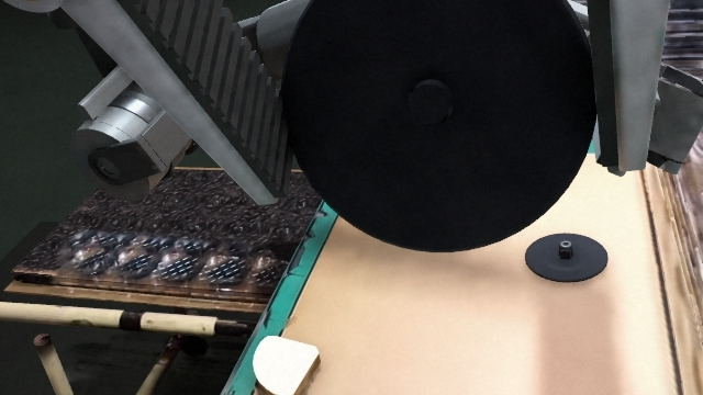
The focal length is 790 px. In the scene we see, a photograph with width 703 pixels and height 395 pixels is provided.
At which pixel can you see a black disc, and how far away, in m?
(587, 259), 0.617 m

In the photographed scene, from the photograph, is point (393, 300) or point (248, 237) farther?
point (248, 237)

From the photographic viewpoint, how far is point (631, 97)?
0.410ft

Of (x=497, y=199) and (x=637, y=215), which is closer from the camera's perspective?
(x=497, y=199)

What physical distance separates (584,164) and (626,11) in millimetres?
664

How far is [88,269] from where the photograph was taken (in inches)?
46.93

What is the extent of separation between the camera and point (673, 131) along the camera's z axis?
0.853ft

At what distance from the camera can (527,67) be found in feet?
0.495

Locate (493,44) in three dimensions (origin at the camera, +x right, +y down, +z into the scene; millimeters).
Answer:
(27, -29, 151)

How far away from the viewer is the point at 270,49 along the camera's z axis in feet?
2.010

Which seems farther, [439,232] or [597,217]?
[597,217]

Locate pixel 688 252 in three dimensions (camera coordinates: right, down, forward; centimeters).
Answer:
(24.4, 4.0, 57.0)

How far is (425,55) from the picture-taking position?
0.155 m

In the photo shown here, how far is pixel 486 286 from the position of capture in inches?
24.16

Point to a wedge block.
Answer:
(287, 359)

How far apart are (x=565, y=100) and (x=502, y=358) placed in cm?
42.1

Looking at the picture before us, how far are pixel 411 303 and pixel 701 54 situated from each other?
1.245 feet

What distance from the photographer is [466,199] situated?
0.161 meters
